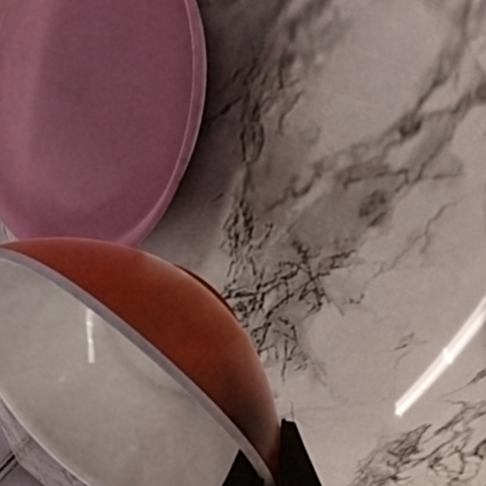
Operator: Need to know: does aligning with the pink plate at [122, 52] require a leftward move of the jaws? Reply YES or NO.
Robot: YES
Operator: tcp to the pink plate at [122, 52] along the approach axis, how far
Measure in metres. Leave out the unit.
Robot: 0.11
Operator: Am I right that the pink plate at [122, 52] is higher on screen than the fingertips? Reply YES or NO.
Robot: YES
